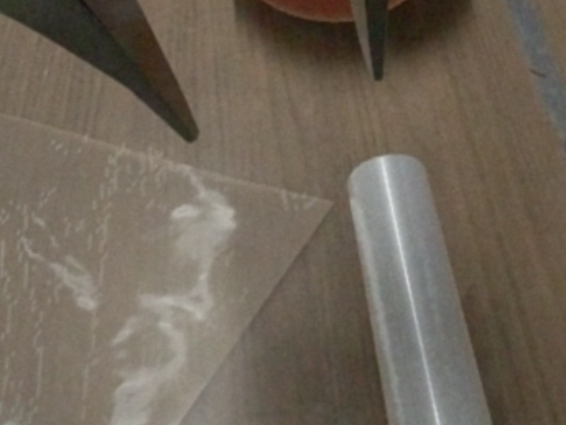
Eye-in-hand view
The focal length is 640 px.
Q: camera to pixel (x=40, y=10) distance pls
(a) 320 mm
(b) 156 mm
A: (b) 156 mm
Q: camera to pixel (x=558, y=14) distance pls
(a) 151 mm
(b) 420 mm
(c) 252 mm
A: (b) 420 mm
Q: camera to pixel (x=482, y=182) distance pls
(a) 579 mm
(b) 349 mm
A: (b) 349 mm
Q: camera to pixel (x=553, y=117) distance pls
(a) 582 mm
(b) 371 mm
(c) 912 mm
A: (b) 371 mm
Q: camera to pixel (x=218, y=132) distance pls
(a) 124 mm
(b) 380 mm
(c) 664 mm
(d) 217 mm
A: (b) 380 mm
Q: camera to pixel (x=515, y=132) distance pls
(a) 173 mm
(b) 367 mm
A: (b) 367 mm
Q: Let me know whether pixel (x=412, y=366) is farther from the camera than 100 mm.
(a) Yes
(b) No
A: (a) Yes
